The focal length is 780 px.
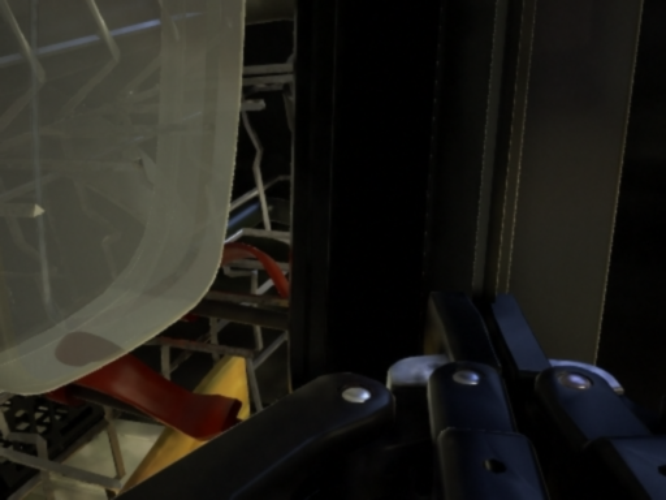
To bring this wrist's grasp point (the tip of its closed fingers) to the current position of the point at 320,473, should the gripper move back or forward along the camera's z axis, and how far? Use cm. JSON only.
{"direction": "back", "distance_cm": 4.4}

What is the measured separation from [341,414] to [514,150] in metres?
0.078

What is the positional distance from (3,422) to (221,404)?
0.100m

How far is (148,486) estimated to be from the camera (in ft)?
0.313

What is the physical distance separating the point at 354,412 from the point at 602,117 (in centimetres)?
10.3

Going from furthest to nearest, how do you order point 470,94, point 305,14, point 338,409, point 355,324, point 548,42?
point 355,324 > point 305,14 > point 470,94 > point 548,42 > point 338,409

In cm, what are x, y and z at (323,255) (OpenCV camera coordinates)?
(-0.4, 0.2, 30.1)

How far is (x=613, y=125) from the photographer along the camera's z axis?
0.181 m

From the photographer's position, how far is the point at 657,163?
917 mm

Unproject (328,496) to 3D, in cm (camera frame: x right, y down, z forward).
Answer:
(-0.1, 3.9, 12.3)

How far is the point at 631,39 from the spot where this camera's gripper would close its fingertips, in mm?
77

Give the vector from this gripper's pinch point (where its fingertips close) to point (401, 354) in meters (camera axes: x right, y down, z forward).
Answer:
(-0.002, 0.023, 0.142)

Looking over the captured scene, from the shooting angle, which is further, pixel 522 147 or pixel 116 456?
pixel 116 456

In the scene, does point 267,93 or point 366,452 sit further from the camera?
point 267,93

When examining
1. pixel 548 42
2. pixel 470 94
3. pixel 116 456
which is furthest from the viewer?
pixel 116 456

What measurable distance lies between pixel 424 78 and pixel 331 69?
0.034 meters

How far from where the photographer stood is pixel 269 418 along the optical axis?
0.364 feet

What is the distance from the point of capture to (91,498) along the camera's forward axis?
641 millimetres

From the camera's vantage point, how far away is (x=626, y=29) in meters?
0.176

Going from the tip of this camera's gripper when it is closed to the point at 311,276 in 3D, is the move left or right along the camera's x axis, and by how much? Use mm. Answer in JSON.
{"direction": "left", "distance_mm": 38}

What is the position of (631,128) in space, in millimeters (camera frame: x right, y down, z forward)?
(352, -144, 919)

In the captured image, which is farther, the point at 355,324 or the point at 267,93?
the point at 267,93

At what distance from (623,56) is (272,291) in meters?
0.643

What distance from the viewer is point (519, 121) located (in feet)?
0.534

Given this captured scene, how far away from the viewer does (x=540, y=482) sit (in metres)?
0.092

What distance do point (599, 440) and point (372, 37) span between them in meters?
0.204

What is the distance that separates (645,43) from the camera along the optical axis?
878mm
